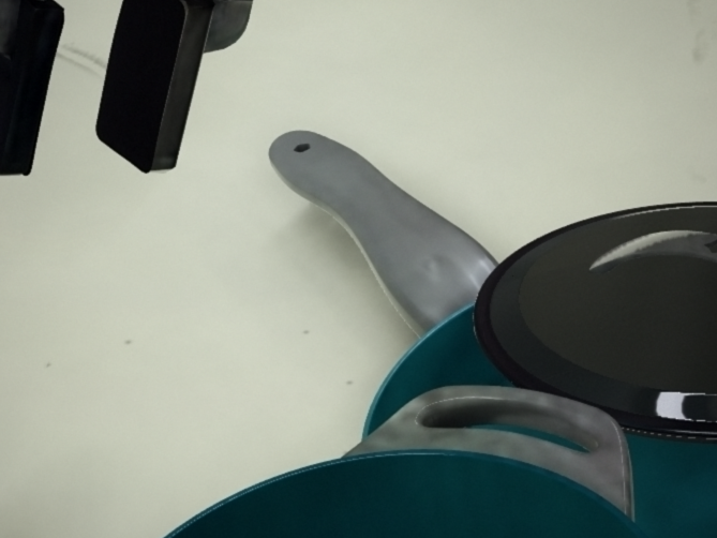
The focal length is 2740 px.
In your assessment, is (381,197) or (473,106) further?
(473,106)

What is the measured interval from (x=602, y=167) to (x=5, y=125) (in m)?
0.241

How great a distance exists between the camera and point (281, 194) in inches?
29.59

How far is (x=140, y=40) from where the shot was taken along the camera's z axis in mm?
558

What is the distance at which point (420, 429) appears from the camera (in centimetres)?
53.3

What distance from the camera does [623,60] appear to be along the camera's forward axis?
30.39 inches

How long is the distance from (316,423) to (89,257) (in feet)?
0.348

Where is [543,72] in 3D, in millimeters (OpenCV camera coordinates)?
(52, -56, 775)

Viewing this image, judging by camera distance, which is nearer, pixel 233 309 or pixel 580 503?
pixel 580 503

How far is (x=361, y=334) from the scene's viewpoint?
27.35 inches

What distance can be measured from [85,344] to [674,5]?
0.666ft

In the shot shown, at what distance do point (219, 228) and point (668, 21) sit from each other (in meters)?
0.145

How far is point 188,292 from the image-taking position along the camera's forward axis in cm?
72.4

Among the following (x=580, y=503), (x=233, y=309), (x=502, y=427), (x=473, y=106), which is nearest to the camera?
(x=580, y=503)

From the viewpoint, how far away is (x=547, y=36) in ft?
2.590

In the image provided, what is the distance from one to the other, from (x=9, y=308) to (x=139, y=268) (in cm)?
3.7

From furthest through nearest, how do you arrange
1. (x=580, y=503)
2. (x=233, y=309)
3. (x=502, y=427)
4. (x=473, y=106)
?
(x=473, y=106), (x=233, y=309), (x=502, y=427), (x=580, y=503)

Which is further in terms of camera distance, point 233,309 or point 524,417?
point 233,309

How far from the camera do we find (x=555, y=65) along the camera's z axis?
2.547ft

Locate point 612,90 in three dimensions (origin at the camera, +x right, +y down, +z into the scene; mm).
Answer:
(71, -50, 761)

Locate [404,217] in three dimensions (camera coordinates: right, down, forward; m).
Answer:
(0.012, -0.013, 0.685)

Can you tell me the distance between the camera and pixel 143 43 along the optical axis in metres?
0.558

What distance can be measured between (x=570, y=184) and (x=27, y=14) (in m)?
0.239
